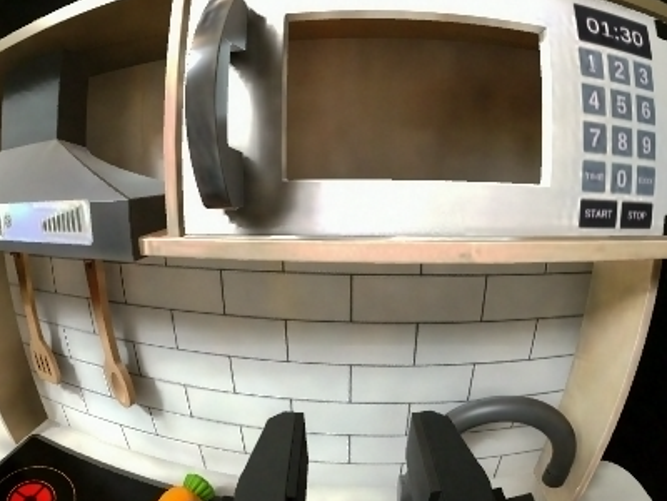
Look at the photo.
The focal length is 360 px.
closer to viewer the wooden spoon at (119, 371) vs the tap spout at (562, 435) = tap spout
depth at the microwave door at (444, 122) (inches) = 5.7
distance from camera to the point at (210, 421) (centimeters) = 29.7
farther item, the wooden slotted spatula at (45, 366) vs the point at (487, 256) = wooden slotted spatula at (45, 366)
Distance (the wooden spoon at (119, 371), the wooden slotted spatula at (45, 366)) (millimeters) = 123
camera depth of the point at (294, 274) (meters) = 0.257
